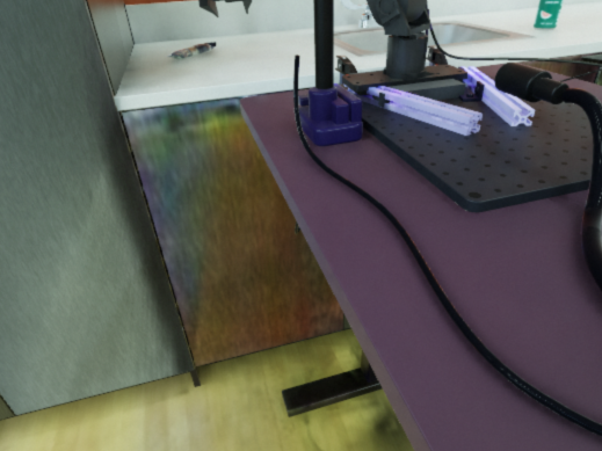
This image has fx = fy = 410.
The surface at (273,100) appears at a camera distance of 742 mm.
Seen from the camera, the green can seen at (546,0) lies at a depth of 1078 mm.
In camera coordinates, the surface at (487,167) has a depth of 442 mm.
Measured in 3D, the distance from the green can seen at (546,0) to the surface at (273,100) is 853 mm.
